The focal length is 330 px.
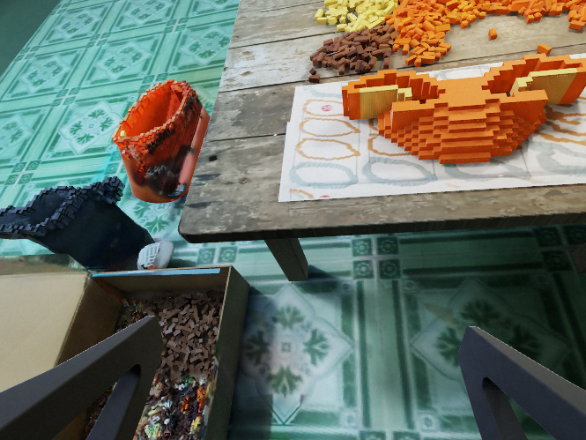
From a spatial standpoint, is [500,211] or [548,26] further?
[548,26]

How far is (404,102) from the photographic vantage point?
0.348 meters

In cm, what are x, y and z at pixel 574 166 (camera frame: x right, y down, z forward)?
(27.5, -5.2, 31.7)

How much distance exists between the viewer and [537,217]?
305mm

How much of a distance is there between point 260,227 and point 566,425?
307 mm

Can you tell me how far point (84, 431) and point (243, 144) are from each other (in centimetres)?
60.1

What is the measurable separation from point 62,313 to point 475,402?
2.330 ft

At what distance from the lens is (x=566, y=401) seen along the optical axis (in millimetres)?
64

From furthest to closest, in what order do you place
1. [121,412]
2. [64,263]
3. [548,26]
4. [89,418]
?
[64,263], [89,418], [548,26], [121,412]

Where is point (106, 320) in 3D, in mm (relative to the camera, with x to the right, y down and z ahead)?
(-376, 203, 667)

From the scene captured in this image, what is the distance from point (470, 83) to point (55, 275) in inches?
30.18

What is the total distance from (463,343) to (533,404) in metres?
0.032

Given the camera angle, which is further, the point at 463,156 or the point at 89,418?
the point at 89,418

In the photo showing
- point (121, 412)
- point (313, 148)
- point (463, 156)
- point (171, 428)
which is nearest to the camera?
point (121, 412)

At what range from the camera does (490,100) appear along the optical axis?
0.329m

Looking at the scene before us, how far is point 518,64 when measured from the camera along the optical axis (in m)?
0.344

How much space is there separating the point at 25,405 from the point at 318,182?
0.327m

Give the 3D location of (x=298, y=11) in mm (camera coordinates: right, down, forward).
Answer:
(9, -349, 558)

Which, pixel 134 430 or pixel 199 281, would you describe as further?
pixel 199 281

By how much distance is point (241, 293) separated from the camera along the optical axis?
63.1 centimetres

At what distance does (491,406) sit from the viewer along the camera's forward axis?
90mm

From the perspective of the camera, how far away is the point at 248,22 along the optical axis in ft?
1.874

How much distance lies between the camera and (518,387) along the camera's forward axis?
0.078 m
